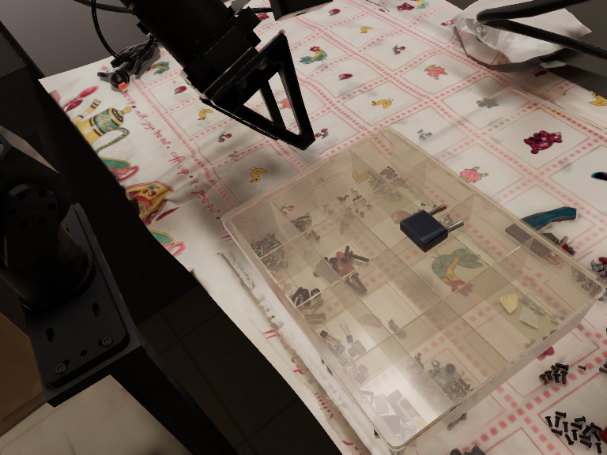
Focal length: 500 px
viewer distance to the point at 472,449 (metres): 0.31
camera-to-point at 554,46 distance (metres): 0.54
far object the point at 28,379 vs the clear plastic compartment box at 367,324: point at 28,379
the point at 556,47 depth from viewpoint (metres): 0.54
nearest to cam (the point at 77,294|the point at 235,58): point at 235,58
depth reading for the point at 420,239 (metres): 0.35
